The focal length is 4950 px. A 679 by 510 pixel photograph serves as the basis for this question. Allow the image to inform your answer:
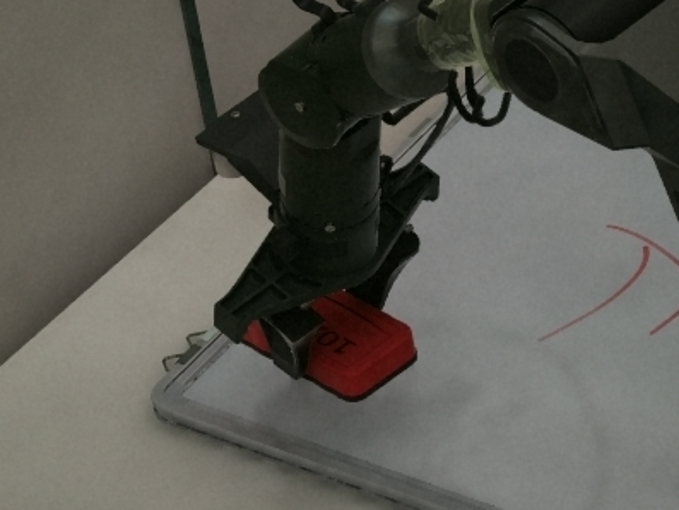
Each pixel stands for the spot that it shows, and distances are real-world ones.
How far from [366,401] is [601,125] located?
1.666 feet

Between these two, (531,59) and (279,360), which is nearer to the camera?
(531,59)

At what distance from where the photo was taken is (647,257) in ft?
9.981

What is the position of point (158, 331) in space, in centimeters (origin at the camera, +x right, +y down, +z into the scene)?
(-11.3, 4.7, 307.7)

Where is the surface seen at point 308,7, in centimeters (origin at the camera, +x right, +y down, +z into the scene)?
(-1.7, -13.6, 271.9)

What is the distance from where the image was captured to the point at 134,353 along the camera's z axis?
306.3 centimetres

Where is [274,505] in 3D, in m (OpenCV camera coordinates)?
(-0.038, 0.148, 2.929)

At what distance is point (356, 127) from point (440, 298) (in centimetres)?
30.5

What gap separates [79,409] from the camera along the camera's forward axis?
3.028 m

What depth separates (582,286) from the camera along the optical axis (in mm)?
3030

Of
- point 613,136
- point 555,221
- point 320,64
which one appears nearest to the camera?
point 613,136

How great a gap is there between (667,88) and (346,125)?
29.0 cm

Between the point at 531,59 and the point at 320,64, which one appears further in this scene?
the point at 320,64

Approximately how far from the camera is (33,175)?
3.085m

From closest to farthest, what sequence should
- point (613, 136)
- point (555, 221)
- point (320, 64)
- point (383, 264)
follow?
point (613, 136), point (320, 64), point (383, 264), point (555, 221)

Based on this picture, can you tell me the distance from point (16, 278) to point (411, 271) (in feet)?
0.819

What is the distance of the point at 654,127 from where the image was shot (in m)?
2.507

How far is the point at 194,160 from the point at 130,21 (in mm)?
136

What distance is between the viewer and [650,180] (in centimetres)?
310.2

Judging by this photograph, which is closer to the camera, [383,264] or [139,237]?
[383,264]

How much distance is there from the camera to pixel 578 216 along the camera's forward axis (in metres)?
3.085

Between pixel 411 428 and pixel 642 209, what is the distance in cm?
23.6

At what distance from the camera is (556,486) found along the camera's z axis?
288.7cm
